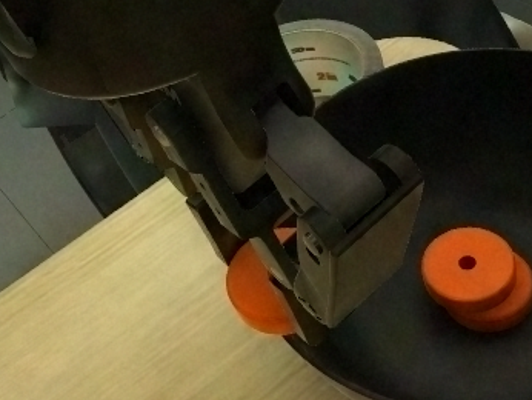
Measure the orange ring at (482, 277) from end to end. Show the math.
True size: about 3.7 cm
Edges: (421, 270), (516, 270)
Size in pixels = 516 - 421 = 95 px
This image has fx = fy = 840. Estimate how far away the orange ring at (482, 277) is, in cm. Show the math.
Distance from the camera = focal length * true size / size in pixels = 840 * 3.7 / 95 = 32.7 cm
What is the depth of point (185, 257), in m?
0.421
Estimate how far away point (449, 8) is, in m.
0.721
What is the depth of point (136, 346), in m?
0.393
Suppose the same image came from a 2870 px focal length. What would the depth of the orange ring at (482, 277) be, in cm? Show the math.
Distance from the camera = focal length * true size / size in pixels = 2870 * 3.7 / 95 = 111.8 cm
